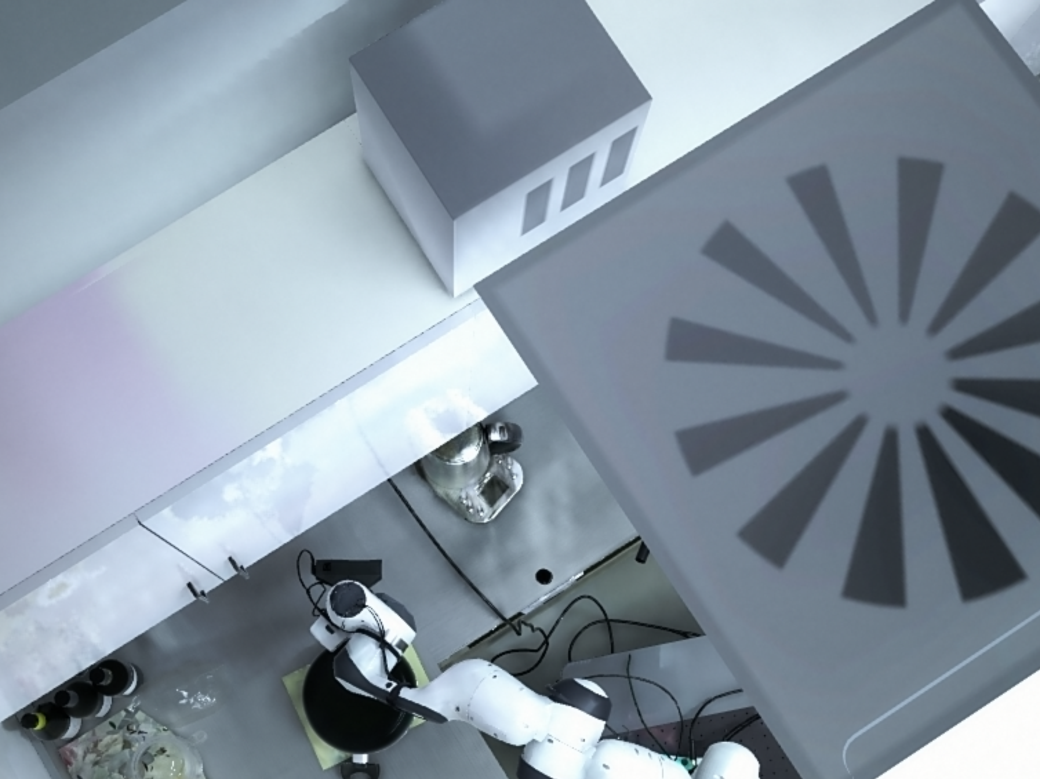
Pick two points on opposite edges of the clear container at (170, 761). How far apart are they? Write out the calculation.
Actual size ≈ 15.8 cm
Edge pixels: (126, 761), (202, 761)
Apparent size = 202 - 126 = 76 px
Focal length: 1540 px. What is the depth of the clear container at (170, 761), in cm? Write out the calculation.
Depth = focal length * actual size / apparent size = 1540 * 15.8 / 76 = 320.2 cm
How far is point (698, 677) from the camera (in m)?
3.203
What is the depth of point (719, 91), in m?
2.122
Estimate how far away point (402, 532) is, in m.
3.308
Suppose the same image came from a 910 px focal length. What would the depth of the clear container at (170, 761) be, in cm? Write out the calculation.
Depth = focal length * actual size / apparent size = 910 * 15.8 / 76 = 189.2 cm
